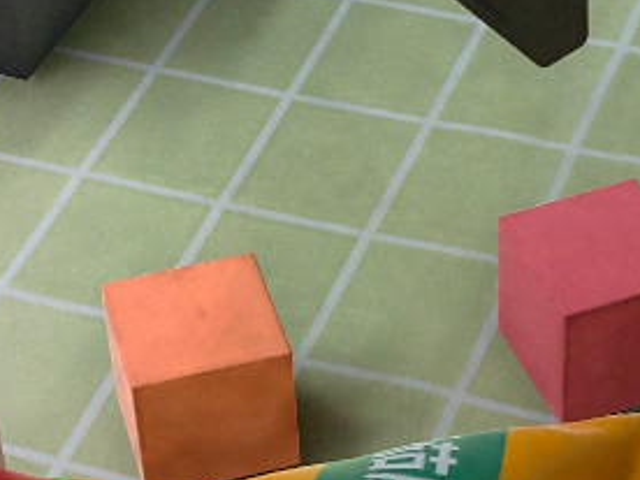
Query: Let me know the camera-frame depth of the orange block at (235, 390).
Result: Approximately 501 mm
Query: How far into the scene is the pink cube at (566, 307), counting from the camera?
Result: Approximately 504 mm
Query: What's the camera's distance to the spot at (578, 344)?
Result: Approximately 509 mm
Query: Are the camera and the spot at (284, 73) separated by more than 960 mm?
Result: No
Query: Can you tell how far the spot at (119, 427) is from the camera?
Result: Approximately 534 mm
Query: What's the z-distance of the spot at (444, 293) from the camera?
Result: Approximately 561 mm
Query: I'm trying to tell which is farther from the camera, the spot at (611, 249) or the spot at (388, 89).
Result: The spot at (388, 89)
